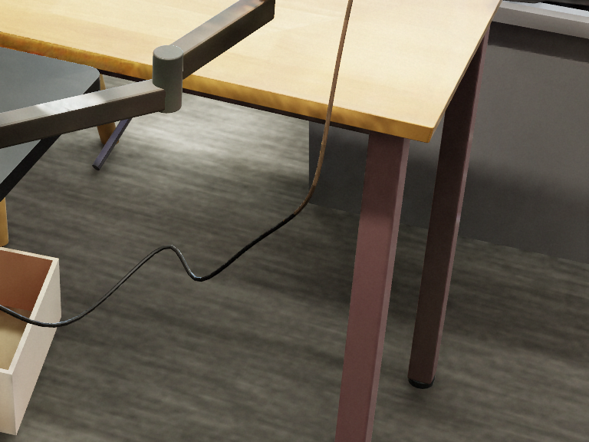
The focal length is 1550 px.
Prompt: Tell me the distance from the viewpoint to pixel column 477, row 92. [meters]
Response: 2.21

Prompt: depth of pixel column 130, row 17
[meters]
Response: 1.80

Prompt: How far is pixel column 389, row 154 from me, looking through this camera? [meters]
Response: 1.72

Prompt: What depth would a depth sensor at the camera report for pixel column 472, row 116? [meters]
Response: 2.21

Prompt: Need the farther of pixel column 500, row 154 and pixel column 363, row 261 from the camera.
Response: pixel column 500, row 154

